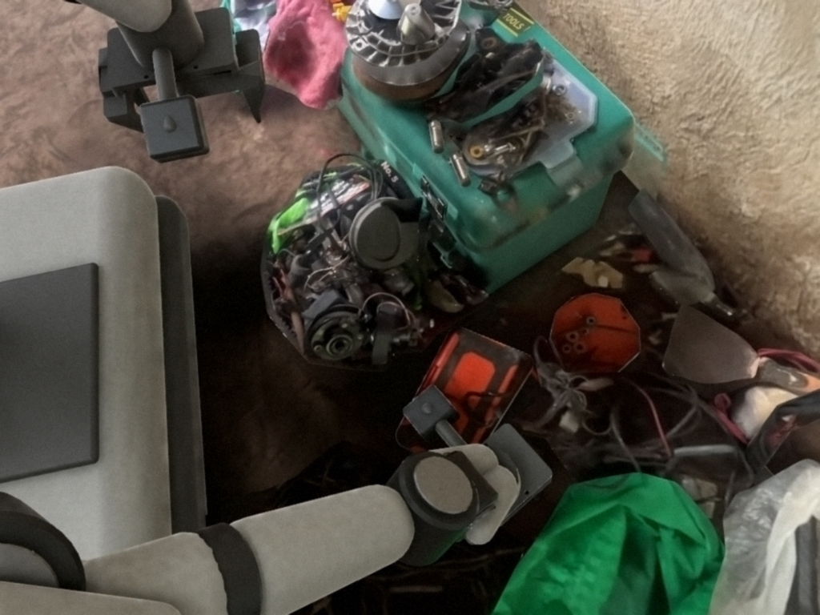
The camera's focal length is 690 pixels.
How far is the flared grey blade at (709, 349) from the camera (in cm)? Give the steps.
True size: about 9.6 cm
Opposite edges: (670, 336), (758, 366)
Apparent size = sqrt((758 - 670)^2 + (366 - 336)^2) = 93 px
Distance = focal length * true size / apparent size = 690 * 9.6 / 93 = 71.2 cm
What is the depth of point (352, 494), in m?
0.452
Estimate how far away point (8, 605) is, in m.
0.274
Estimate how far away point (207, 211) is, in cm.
93.1
